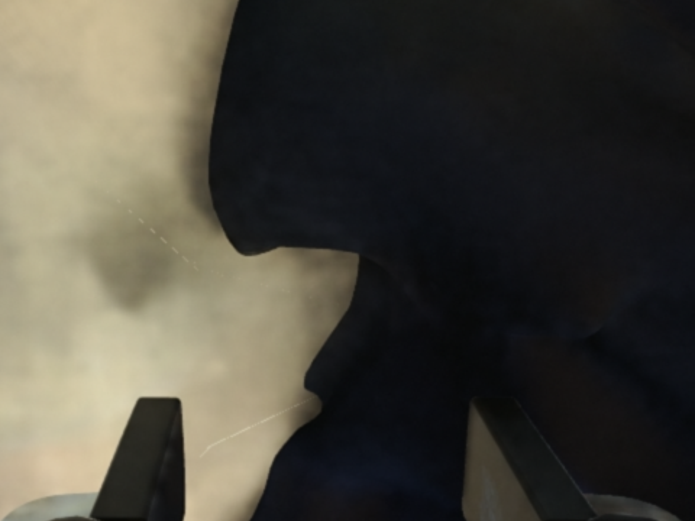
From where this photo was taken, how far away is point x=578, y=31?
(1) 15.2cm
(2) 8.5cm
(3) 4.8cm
(1)
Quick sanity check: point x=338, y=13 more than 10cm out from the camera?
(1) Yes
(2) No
(1)
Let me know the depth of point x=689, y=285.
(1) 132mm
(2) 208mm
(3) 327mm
(1)
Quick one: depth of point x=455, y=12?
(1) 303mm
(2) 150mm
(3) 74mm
(2)
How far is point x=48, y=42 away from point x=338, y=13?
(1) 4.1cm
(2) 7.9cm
(2)
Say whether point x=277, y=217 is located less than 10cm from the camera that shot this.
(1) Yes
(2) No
(2)
